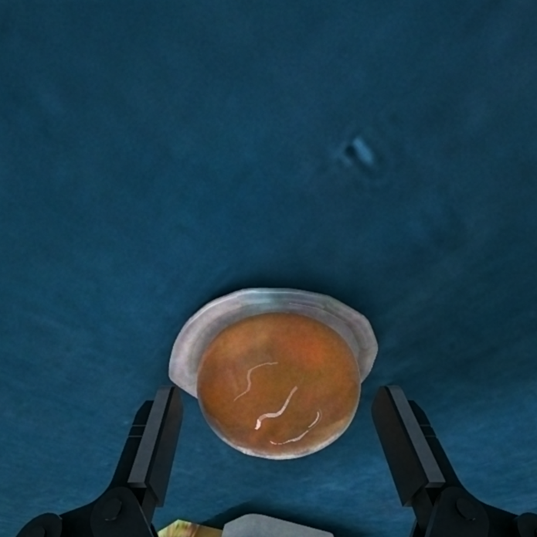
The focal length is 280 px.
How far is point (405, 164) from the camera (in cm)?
8.9
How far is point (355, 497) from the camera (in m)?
0.258
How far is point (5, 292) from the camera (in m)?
0.120
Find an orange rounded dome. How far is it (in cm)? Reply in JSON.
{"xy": [290, 357], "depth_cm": 9.9}
